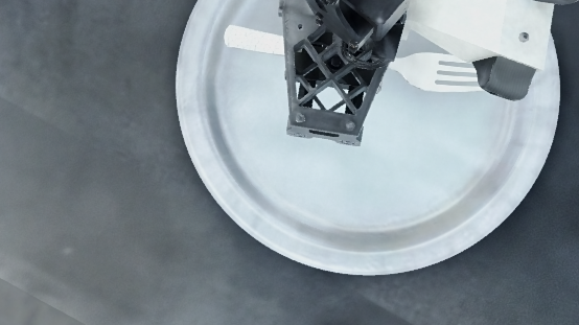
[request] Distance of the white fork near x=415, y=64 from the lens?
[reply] 88.3 cm
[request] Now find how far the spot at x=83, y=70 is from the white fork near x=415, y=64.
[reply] 23.8 cm
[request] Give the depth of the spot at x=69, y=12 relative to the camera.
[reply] 95.1 cm
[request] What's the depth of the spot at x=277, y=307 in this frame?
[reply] 90.9 cm
